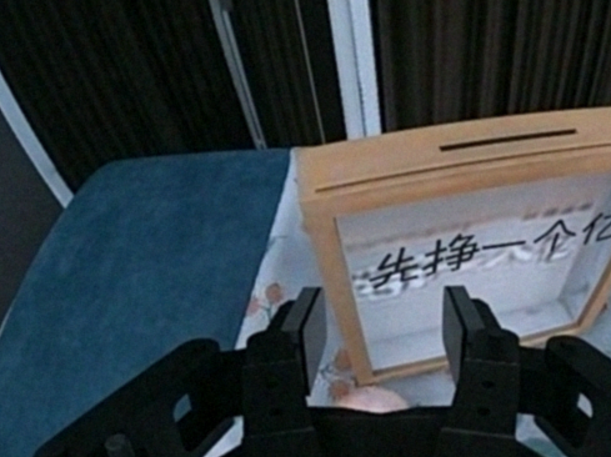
### Would you say pixel column 462, row 350 or pixel column 595, row 311 is farther from the camera?
1: pixel column 595, row 311
2: pixel column 462, row 350
1

### From the camera's point of view, is pixel column 381, row 455 or pixel column 587, row 339 farther away?
1: pixel column 381, row 455
2: pixel column 587, row 339
2

### Of the two, pixel column 149, row 171 and pixel column 103, row 285, which one is farther back?
1: pixel column 103, row 285
2: pixel column 149, row 171
2

### the depth at pixel column 233, row 452?
1: 38 mm
2: 72 mm
3: 19 mm
4: 139 mm
2

### Any idea how far pixel column 149, row 171 is from pixel column 103, row 285?
1: 571 mm
2: 341 mm
3: 204 mm
4: 122 mm
3

